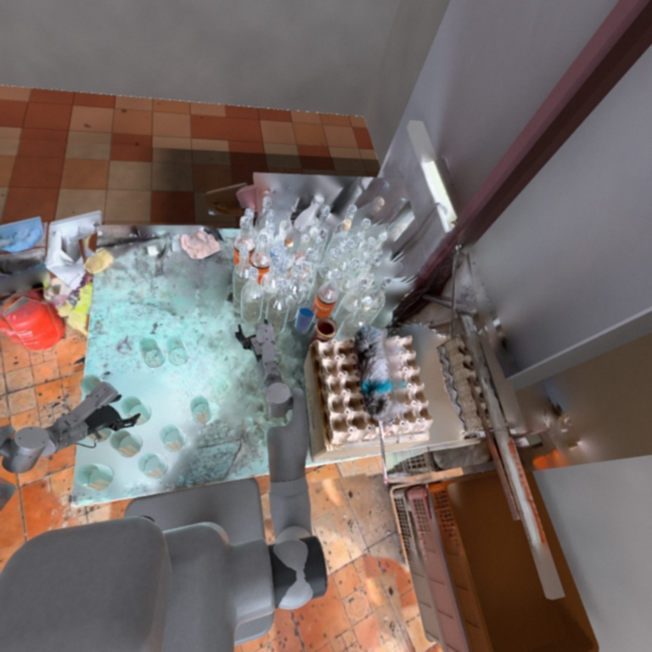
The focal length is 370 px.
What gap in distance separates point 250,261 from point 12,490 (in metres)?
0.881

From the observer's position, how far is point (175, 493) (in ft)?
4.430

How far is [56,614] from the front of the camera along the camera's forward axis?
0.992ft

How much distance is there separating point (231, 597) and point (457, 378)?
0.880 metres

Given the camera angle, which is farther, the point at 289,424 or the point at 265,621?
the point at 265,621

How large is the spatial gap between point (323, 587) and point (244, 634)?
956 millimetres

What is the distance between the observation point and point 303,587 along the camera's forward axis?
53.7 cm

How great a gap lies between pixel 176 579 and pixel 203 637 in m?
0.077

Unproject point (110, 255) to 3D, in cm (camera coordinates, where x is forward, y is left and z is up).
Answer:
(129.0, 75.5, 24.9)

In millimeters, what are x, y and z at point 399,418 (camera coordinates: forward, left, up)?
(1008, -201, -255)

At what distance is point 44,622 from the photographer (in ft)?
0.974

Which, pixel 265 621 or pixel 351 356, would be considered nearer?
pixel 351 356

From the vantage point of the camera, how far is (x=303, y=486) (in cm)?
85.3

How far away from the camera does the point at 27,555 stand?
347mm

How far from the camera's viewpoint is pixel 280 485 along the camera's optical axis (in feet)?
2.757

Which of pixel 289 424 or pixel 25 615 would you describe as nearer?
pixel 25 615

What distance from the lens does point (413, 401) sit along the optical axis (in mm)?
1028

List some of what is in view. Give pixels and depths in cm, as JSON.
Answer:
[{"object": "brown cardboard box", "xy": [311, 394], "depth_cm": 111.2}, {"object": "glass bottle", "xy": [250, 314], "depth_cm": 124.6}]
